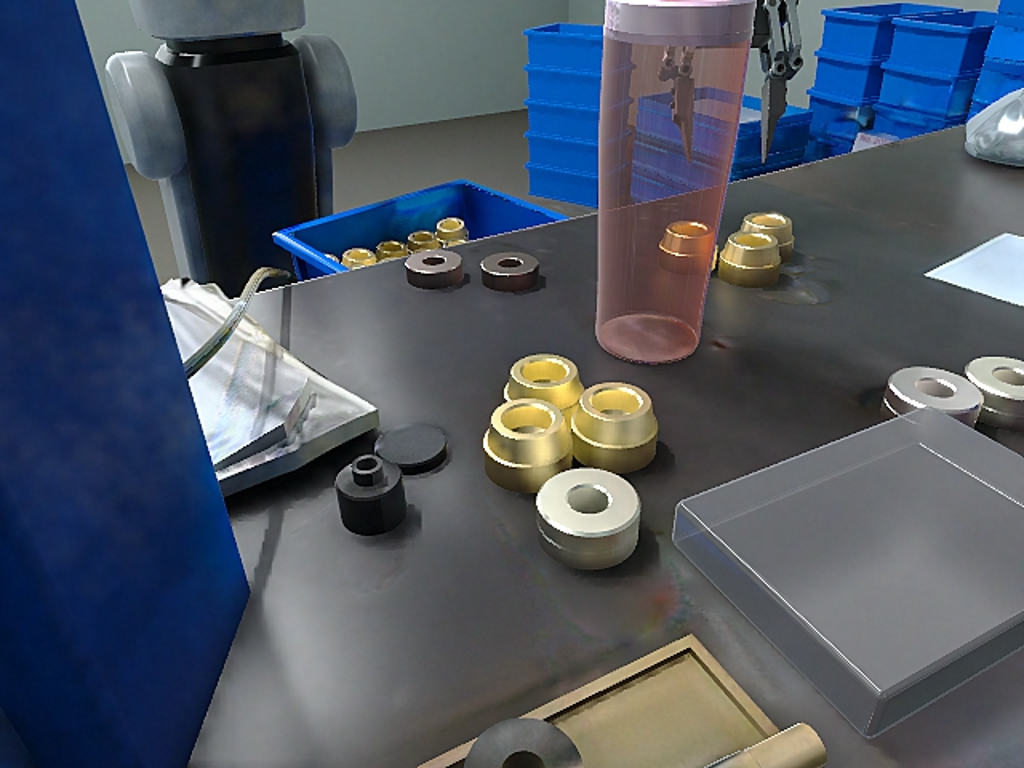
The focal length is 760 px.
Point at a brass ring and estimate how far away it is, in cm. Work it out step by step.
Position in the image: (620, 447)
Edge pixels: (571, 428), (657, 428)
Size in pixels = 657 - 571 = 86 px
True size ≈ 3.9 cm
Depth = focal length × true size / size in pixels = 760 × 3.9 / 86 = 34.5 cm
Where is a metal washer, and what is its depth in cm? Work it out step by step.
Position in the image: (432, 264)
Edge pixels: (406, 272), (462, 266)
Size in pixels = √((462 - 406)² + (272 - 266)²) = 56 px
True size ≈ 3.8 cm
Depth = focal length × true size / size in pixels = 760 × 3.8 / 56 = 51.6 cm
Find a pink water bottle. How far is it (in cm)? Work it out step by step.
Position in the image: (655, 146)
Edge pixels: (598, 176), (727, 183)
Size in pixels = √((727 - 598)² + (183 - 176)²) = 129 px
True size ≈ 6.5 cm
Depth = focal length × true size / size in pixels = 760 × 6.5 / 129 = 38.3 cm
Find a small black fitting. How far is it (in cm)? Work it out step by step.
Position in the image: (364, 480)
Edge pixels: (364, 456), (378, 534)
Size in pixels = √((378 - 364)² + (534 - 456)²) = 79 px
True size ≈ 3.3 cm
Depth = focal length × true size / size in pixels = 760 × 3.3 / 79 = 31.7 cm
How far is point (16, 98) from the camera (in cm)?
15.7
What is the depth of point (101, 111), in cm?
18.9
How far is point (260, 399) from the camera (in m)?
0.37
